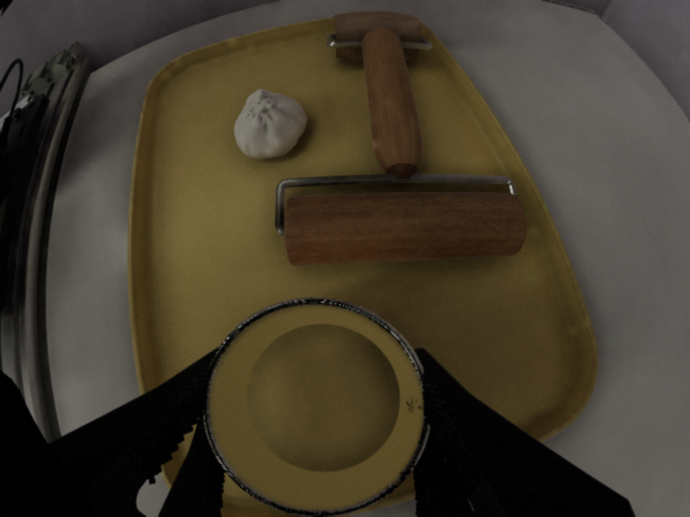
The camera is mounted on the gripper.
How far does the camera sit from pixel 320,189 (m)? 0.158 m.
What's the camera's distance to pixel 107,83 (m)? 0.205 m.
i need the depth for the wooden double-ended rolling pin @ 456,236
Use m. 0.122 m.
camera to the white dough bun @ 274,135 distance pls
Use m. 0.144 m.
What depth does the camera see the round ring cutter @ 264,477 at (m)? 0.074 m.
